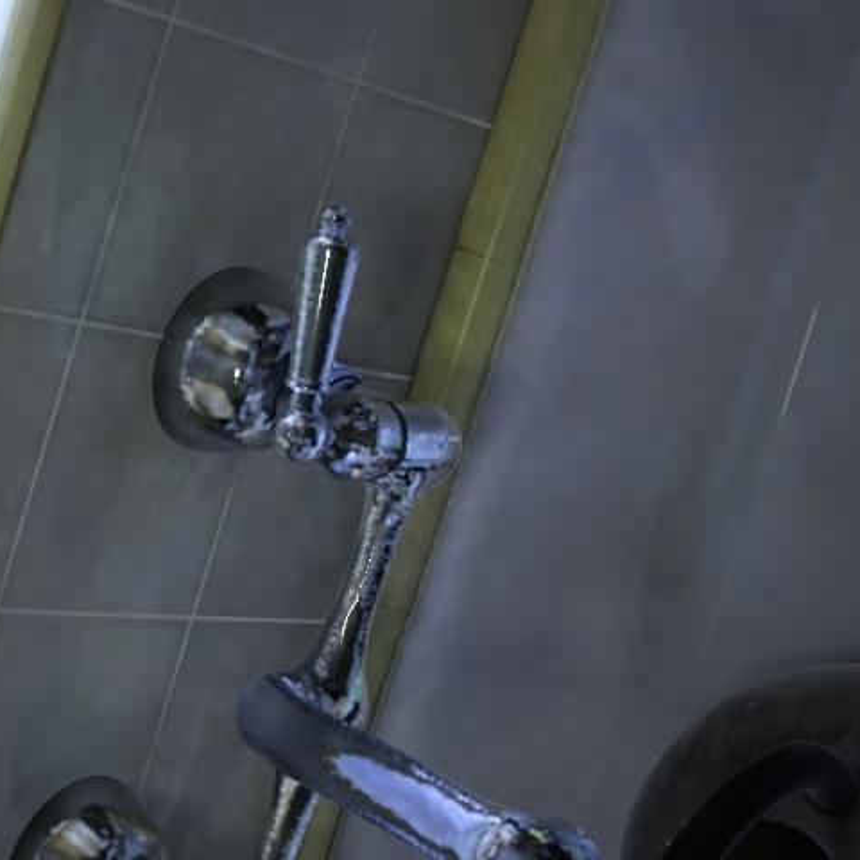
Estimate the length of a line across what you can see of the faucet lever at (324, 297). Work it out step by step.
Physical span ~ 8.7 cm
Opposite edges: (296, 461), (340, 204)
Span in the image = sqrt((340 - 296)**2 + (461 - 204)**2) = 261 px
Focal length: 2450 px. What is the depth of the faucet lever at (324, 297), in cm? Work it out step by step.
Distance from the camera = focal length * physical span / span in the image = 2450 * 8.7 / 261 = 81.7 cm
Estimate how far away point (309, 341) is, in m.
0.81
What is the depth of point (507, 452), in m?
1.03
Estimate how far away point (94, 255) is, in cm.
85.7
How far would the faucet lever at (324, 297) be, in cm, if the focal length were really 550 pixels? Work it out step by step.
Distance from the camera = focal length * physical span / span in the image = 550 * 8.7 / 261 = 18.3 cm
